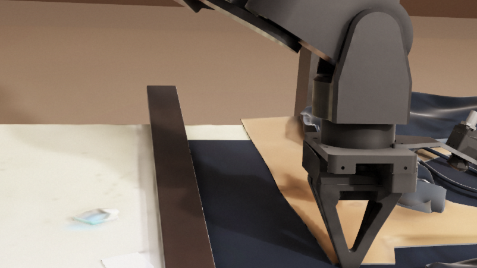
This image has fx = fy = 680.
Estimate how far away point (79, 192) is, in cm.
61.6
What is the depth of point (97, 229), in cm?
56.3
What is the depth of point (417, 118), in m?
0.78
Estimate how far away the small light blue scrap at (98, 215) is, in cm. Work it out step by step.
True size ≈ 3.4 cm
Endpoints: (77, 220), (118, 211)
Size in pixels = √((118 - 77)² + (220 - 211)²) = 42 px
Distance from the camera = focal length × true size / size in pixels = 680 × 3.4 / 42 = 55.0 cm
